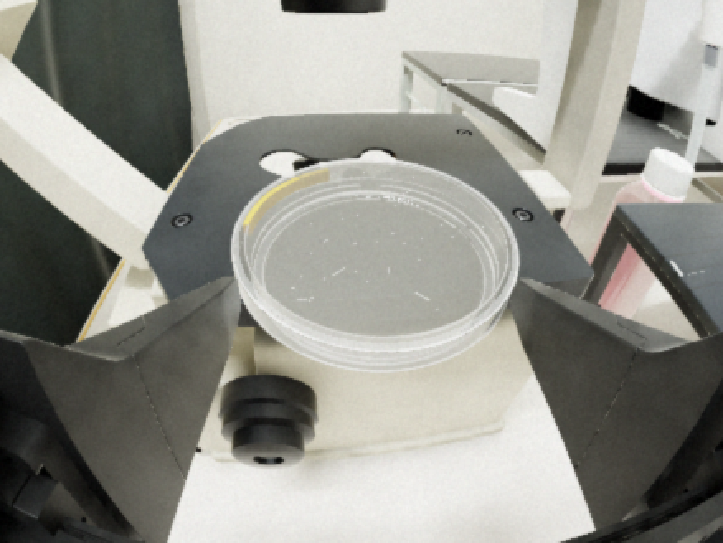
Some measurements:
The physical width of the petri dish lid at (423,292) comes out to eighty-five millimetres.
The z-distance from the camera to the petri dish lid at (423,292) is one hundred three millimetres.
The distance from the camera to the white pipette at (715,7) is one hundred seventy-two millimetres.
